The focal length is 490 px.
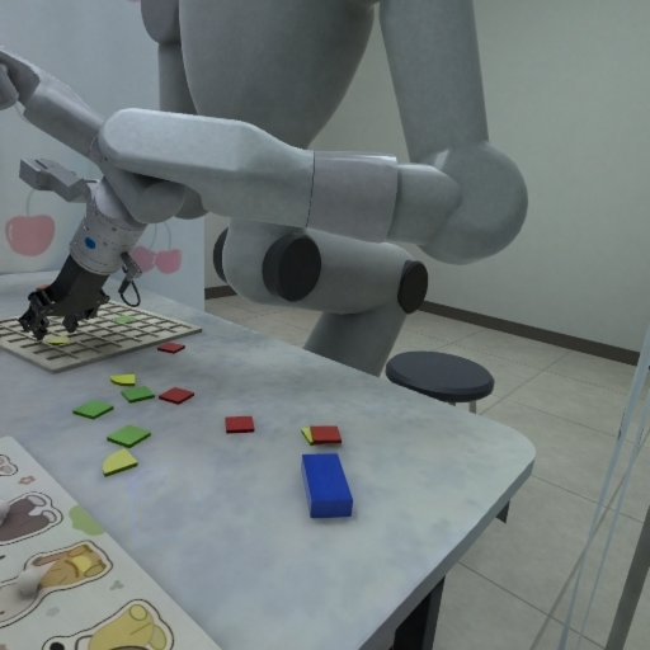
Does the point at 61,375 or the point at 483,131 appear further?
the point at 61,375

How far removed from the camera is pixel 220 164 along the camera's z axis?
43.5 centimetres

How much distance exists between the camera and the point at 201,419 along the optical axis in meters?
0.47

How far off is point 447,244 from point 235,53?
1.191 feet

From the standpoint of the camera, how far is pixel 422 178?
1.572 feet

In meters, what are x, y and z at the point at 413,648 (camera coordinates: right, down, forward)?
(0.094, 0.345, 0.520)

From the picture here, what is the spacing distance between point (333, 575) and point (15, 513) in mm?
210

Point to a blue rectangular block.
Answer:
[323, 493]

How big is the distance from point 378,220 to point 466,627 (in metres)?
1.08

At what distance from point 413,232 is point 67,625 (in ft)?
1.35

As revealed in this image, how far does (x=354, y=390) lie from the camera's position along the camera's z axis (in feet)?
1.84

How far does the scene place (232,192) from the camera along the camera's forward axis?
449 mm

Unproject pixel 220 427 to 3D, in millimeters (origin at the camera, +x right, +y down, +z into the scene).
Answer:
(-98, 96, 457)

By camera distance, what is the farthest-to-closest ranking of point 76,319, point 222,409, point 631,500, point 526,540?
point 631,500 → point 526,540 → point 76,319 → point 222,409

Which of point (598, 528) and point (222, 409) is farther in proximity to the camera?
point (598, 528)

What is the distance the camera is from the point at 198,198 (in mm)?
930

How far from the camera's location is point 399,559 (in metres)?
0.31

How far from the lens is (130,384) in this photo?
0.53 m

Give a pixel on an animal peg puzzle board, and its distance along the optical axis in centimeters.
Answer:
[94, 598], 26.1 centimeters
